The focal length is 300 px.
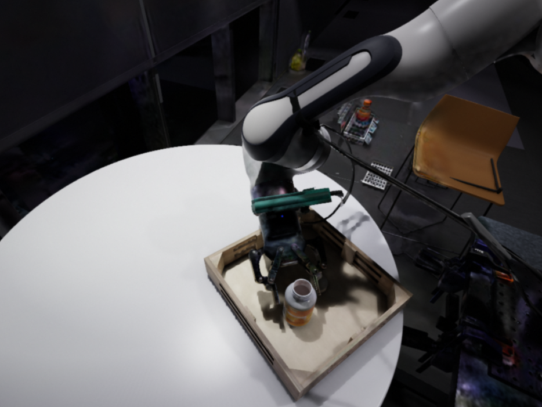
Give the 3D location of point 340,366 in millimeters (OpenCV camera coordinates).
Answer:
(120, 281, 520)

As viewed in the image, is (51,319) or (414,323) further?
(414,323)

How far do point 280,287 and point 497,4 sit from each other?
0.54 metres

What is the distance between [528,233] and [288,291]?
704 mm

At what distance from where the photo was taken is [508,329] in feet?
1.99

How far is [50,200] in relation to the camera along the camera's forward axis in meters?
0.79

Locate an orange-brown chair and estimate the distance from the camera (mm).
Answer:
[472,141], 1644 mm

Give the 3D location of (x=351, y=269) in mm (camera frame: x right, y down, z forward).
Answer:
(176, 144, 665)

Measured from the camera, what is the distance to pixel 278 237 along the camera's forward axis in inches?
22.16

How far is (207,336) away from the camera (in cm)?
54.8

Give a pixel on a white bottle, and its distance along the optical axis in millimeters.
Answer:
(294, 295), 516 millimeters

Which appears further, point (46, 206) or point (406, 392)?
point (406, 392)

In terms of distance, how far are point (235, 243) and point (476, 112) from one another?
1.55m

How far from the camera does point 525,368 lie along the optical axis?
1.819 ft

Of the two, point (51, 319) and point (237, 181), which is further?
point (237, 181)

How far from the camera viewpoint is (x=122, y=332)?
0.55 meters

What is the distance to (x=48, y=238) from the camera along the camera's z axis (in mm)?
696

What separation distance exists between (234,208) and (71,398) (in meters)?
0.49

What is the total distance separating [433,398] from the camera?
1326 millimetres
